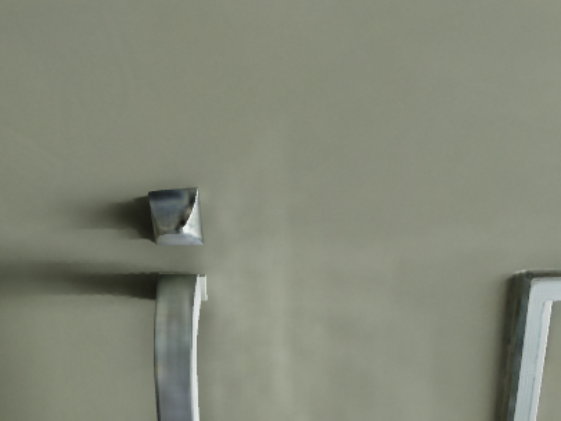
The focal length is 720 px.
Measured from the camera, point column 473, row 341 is 19.9 centimetres away.
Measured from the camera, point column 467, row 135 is 17.9 centimetres away.
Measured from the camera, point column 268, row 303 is 19.2 centimetres away.
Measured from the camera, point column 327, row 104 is 17.5 centimetres away.
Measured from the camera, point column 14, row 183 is 17.7 centimetres away.
